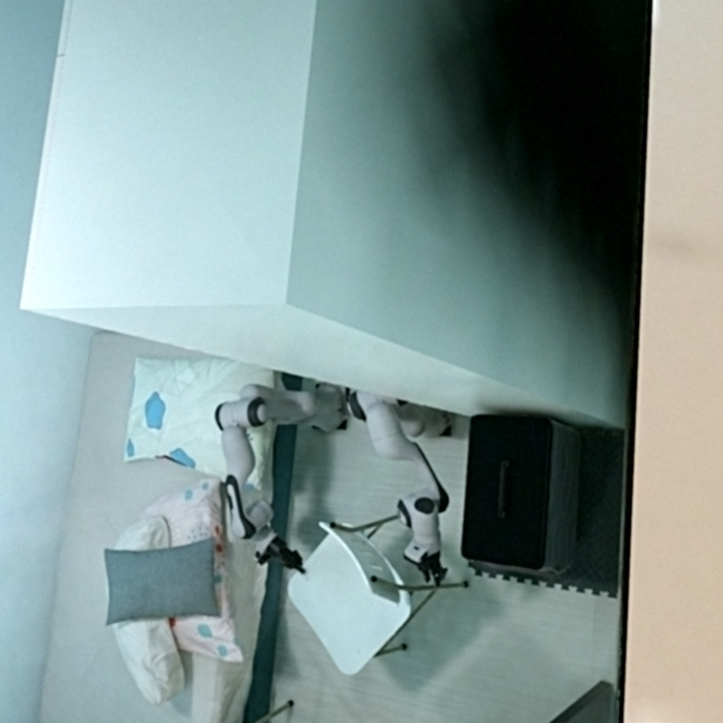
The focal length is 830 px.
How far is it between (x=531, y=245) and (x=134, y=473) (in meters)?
2.264

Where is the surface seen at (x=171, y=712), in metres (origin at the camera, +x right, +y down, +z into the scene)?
(-0.769, 1.417, 3.386)

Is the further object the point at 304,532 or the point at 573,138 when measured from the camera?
the point at 304,532

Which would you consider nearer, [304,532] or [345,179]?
[345,179]

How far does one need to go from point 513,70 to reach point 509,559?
4.631ft

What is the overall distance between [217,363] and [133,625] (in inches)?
42.01

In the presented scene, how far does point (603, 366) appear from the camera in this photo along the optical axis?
2766mm

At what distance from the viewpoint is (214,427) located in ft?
11.003

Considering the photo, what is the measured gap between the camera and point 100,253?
4.307ft

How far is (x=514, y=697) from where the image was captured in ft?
10.429

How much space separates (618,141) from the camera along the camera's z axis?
2.925 m

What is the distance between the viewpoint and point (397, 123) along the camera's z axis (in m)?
1.408

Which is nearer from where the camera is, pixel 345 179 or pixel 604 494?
pixel 345 179

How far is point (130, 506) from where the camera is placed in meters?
3.631

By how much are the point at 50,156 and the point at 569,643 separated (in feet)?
8.396

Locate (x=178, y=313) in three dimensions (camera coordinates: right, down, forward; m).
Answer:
(-0.283, -0.075, 1.287)

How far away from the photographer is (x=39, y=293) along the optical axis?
4.488 feet
